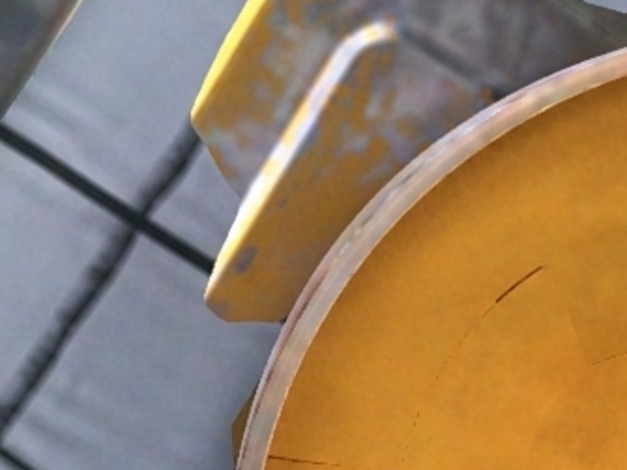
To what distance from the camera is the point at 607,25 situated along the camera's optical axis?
0.656 feet

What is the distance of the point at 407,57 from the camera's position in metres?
0.195

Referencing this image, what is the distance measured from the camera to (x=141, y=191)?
0.630 feet

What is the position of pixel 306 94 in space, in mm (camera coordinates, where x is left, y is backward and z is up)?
(1, -194, 19)

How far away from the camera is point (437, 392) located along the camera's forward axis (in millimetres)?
158

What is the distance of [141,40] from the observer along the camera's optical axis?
7.46 inches

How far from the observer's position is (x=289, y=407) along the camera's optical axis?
6.11 inches

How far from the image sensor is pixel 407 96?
0.196 m

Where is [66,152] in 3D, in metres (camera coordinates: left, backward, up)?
(0.033, -0.190, 0.011)

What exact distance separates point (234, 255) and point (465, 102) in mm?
39

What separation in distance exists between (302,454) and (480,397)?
0.022 metres

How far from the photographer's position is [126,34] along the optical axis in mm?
189

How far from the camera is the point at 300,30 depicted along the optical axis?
19.3cm

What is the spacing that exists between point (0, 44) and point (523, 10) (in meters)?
0.072

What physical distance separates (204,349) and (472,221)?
0.057 metres

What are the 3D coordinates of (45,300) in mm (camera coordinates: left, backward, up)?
(37, -192, -9)

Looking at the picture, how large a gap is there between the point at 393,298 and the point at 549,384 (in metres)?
0.026
